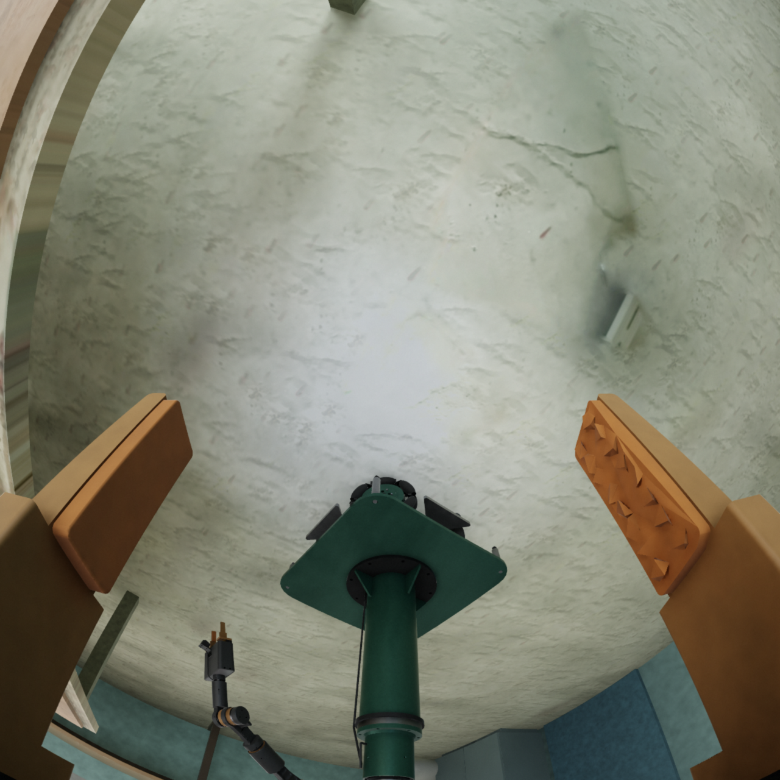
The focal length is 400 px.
* **pixel (31, 131) left/right of gripper:** left
* **pixel (73, 116) left/right of gripper:** left
* **pixel (38, 119) left/right of gripper:** left
